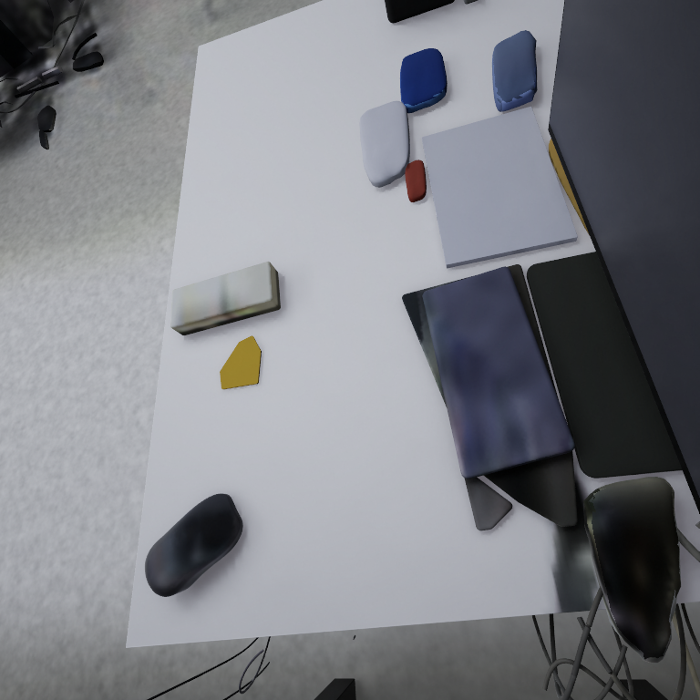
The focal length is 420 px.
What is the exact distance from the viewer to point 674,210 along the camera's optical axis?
25.4 centimetres

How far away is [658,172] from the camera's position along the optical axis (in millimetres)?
263

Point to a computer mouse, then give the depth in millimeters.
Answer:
(216, 519), 435 millimeters

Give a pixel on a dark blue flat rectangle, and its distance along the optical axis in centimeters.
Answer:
(482, 414), 40.4 centimeters

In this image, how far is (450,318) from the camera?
450mm

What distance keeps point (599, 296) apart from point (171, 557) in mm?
497

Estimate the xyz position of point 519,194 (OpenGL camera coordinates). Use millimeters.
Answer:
(201, 184, -501)

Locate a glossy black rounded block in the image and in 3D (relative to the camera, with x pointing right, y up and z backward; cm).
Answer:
(643, 519), at (23.0, -13.3, -33.2)

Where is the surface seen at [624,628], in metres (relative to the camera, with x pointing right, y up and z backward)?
(0.203, -0.206, -0.313)

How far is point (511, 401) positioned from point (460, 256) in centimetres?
18.3

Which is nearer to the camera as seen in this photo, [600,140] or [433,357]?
[600,140]

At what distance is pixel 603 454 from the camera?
0.376 metres

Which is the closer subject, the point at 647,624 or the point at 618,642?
the point at 647,624

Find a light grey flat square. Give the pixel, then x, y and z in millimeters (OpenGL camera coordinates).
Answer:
[489,186], at (171, 199, -517)

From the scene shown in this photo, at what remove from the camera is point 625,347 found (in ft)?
1.328

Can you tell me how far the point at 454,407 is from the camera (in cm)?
41.3

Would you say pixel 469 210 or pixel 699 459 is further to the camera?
pixel 469 210

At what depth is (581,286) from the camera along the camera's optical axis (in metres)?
0.439

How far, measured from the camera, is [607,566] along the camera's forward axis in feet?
1.077

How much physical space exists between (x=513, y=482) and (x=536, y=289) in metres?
0.202

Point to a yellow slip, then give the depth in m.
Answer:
(238,366), 0.524 m

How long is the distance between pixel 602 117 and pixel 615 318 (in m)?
0.187
